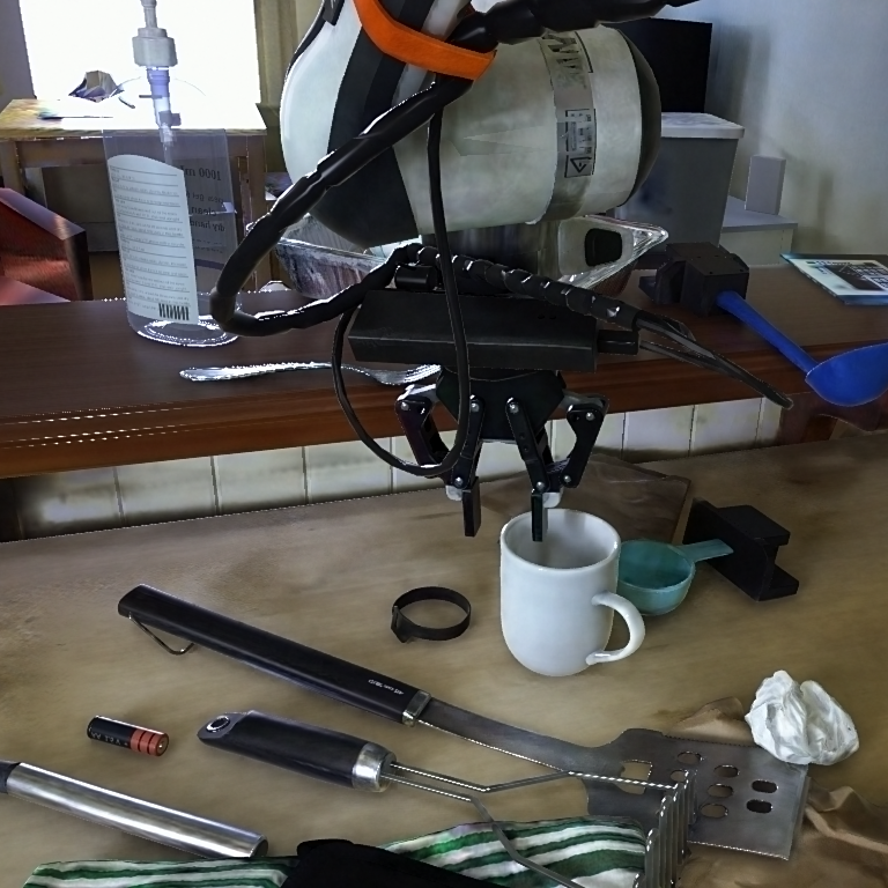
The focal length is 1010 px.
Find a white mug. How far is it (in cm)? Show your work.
Location: (540, 624)
Opposite edges: (500, 606), (618, 574)
Apparent size = sqrt((618 - 500)**2 + (606 - 574)**2) = 122 px
Real size ~ 8.5 cm
Depth = focal length * real size / apparent size = 1010 * 8.5 / 122 = 70.4 cm
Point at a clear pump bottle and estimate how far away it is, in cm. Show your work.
Location: (172, 222)
Opposite edges: (154, 65), (193, 345)
Apparent size = sqrt((193 - 154)**2 + (345 - 65)**2) = 283 px
Real size ~ 20.9 cm
Depth = focal length * real size / apparent size = 1010 * 20.9 / 283 = 74.6 cm
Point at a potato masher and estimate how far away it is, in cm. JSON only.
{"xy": [232, 731], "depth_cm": 61.7}
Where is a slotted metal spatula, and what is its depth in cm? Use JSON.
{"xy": [353, 688], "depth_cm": 66.1}
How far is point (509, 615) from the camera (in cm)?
69.2
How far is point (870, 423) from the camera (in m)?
0.973
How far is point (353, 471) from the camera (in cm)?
97.6
